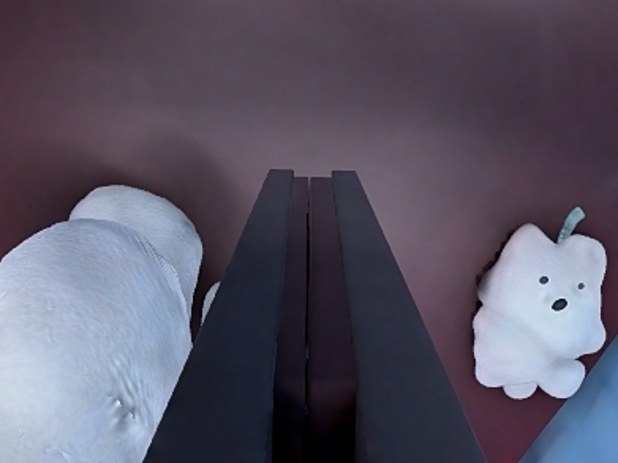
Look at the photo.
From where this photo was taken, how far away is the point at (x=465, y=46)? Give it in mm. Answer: 285
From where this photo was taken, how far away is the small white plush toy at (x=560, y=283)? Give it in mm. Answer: 282
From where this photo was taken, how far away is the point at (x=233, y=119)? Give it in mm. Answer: 294
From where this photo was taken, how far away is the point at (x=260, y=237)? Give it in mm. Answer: 66
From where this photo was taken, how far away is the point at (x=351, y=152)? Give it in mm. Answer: 297
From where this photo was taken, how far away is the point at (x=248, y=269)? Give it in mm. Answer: 59
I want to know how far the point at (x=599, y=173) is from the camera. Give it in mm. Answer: 296
